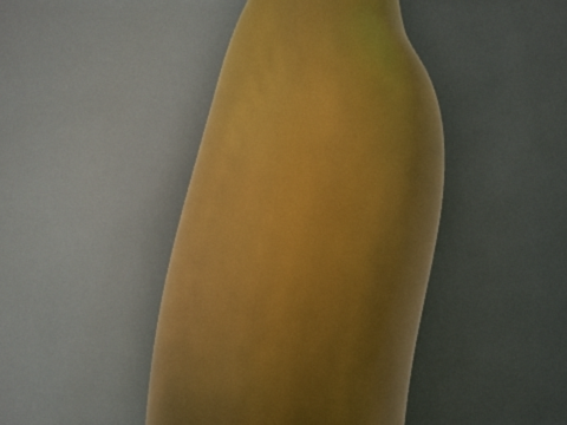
measured depth of the surface at [365, 84] ... 9.4 centimeters.
measured depth of the surface at [344, 50] ... 9.6 centimeters.
measured depth of the surface at [164, 296] ... 10.0 centimeters.
measured depth of the surface at [497, 351] ... 13.5 centimeters.
